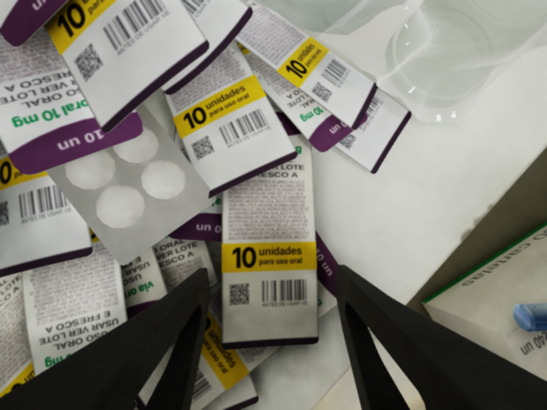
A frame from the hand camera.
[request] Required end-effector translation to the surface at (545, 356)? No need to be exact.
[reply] right: 18 cm; down: 9 cm; forward: 2 cm
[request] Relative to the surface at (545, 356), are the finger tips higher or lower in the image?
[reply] higher
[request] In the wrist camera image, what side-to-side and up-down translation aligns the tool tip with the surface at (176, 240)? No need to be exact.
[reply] left: 5 cm; up: 1 cm
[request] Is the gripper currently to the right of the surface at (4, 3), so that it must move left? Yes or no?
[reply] yes
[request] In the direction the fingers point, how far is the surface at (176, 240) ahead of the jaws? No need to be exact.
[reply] 2 cm
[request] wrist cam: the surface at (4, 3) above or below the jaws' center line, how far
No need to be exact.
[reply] up: 10 cm
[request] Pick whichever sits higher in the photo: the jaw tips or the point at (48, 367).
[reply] the jaw tips
